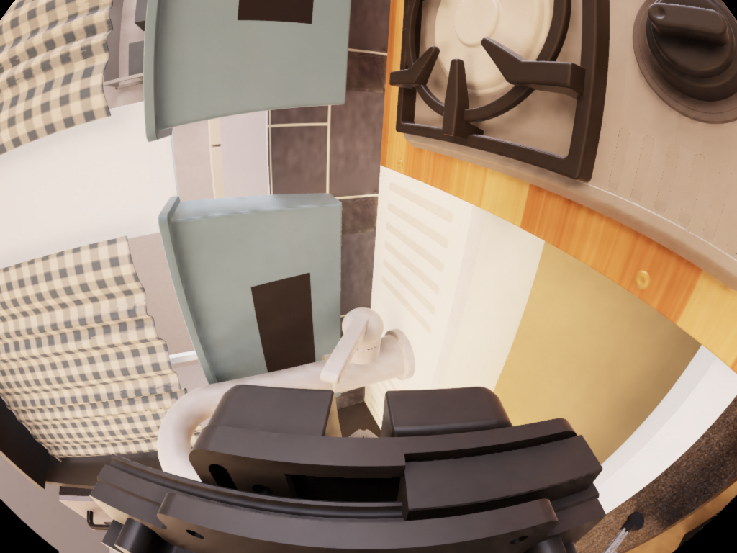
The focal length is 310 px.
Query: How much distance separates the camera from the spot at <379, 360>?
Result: 25.9 centimeters
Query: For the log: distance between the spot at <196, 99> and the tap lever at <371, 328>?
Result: 19.9 centimeters
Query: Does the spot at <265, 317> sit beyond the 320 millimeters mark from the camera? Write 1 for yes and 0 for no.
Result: 0
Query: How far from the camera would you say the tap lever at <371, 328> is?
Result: 23.3 centimeters
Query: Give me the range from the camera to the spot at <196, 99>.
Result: 14.0 centimeters
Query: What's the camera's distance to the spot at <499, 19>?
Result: 9.5 centimeters
